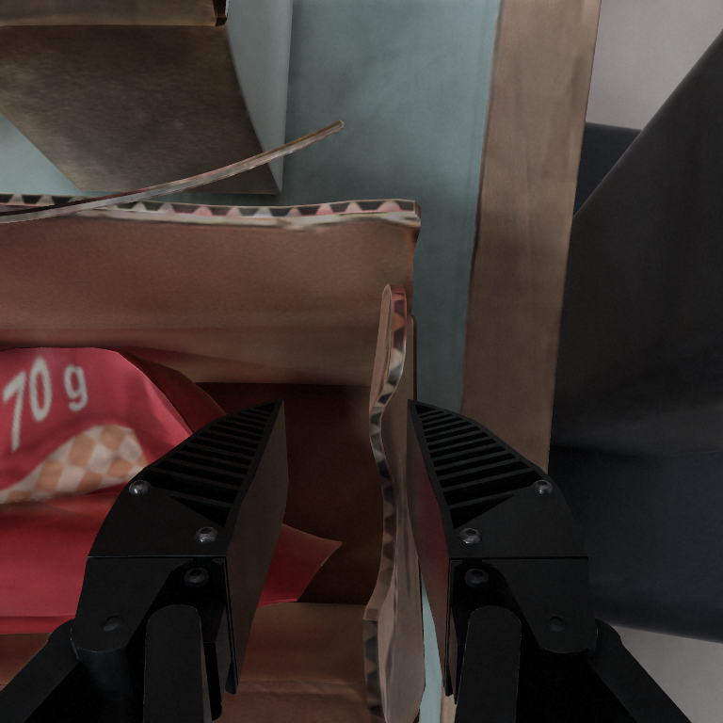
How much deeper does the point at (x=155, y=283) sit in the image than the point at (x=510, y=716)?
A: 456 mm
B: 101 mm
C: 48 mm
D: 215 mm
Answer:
B
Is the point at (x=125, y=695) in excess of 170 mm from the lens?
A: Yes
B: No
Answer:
B
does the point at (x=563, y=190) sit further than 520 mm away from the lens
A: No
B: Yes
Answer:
A
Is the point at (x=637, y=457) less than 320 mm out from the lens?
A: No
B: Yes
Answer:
A
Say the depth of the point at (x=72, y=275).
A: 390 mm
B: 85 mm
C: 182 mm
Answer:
C
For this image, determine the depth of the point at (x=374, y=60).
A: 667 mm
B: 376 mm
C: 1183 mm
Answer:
B
